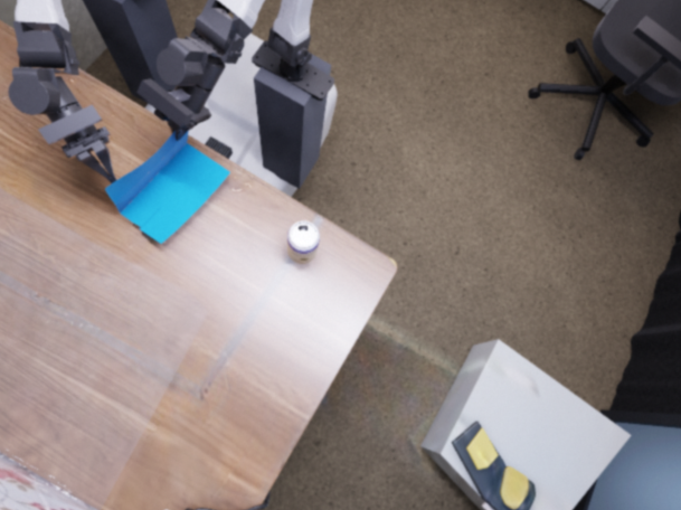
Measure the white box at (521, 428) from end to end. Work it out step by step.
Real size ≈ 52.0 cm
Edge pixels: (468, 497), (558, 382)
Size in the image = √((558 − 468)² + (497 − 382)²) = 146 px
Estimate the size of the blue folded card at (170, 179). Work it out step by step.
Real size ≈ 21.4 cm
Edge pixels: (130, 220), (199, 151)
Size in the image = √((199 − 130)² + (220 − 151)²) = 98 px
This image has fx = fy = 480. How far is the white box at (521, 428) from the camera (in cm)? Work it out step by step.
Distance from the camera = focal length × real size / size in the image = 480 × 52.0 / 146 = 171.0 cm
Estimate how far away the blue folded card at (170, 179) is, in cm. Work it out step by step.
Distance from the camera = focal length × real size / size in the image = 480 × 21.4 / 98 = 104.8 cm
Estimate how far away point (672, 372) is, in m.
1.786
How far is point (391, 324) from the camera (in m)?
1.958
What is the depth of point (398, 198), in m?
2.100
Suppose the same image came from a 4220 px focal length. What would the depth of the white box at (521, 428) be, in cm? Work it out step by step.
Distance from the camera = focal length × real size / size in the image = 4220 × 52.0 / 146 = 1503.0 cm
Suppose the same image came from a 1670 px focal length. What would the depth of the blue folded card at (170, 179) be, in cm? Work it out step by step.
Distance from the camera = focal length × real size / size in the image = 1670 × 21.4 / 98 = 364.7 cm
